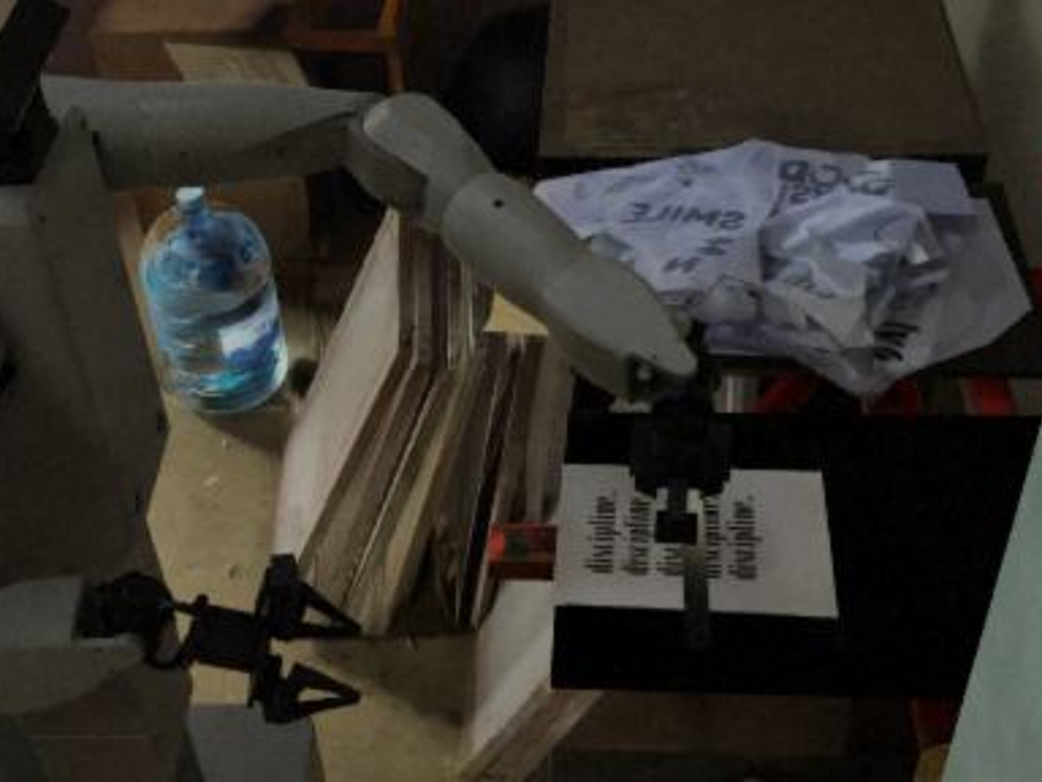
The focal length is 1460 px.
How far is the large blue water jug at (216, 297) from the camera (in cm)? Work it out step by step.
Real span ≈ 26.2 cm
Edges: (149, 314), (273, 283)
Apparent span = √((273 − 149)² + (314 − 283)²) = 128 px
Distance = focal length × real span / apparent span = 1460 × 26.2 / 128 = 298.8 cm
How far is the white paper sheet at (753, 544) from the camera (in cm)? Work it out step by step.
Real span ≈ 13.5 cm
Edges: (705, 547), (829, 540)
Apparent span = √((829 − 705)² + (547 − 540)²) = 124 px
Distance = focal length × real span / apparent span = 1460 × 13.5 / 124 = 159.0 cm
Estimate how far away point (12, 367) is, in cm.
135.3
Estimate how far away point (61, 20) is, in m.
1.267
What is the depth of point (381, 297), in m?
2.475
